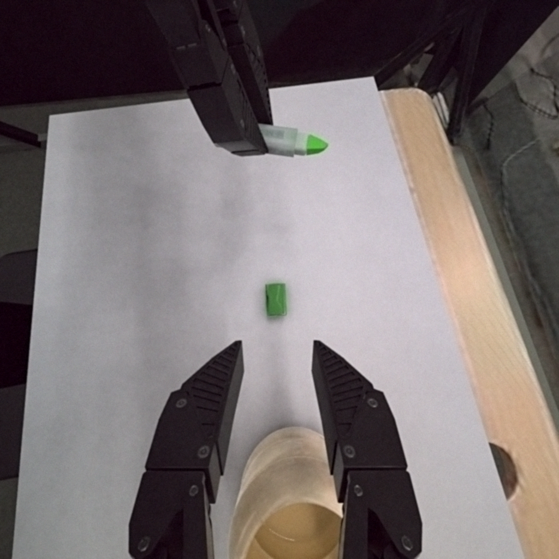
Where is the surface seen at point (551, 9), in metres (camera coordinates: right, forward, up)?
(0.849, 0.711, 0.843)

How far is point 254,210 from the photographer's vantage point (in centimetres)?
30.7

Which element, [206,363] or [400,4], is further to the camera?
[400,4]

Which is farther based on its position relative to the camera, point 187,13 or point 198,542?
point 187,13

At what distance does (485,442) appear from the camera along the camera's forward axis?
24.6 centimetres

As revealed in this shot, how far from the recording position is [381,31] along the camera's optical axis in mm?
1037

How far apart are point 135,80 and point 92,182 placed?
1205mm

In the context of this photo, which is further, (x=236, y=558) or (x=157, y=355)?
(x=157, y=355)

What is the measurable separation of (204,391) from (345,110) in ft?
1.345

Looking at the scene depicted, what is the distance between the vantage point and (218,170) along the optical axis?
32.0 centimetres

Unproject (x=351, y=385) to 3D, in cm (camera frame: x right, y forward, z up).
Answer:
(3.8, 11.9, -5.5)

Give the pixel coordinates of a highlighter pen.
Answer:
(275, 143)

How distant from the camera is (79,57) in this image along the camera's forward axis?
974mm

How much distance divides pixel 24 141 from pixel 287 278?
1.535m

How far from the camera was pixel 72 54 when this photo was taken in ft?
3.152

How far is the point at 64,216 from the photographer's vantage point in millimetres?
304

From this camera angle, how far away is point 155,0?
10.3 centimetres

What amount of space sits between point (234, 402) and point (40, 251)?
0.342 metres
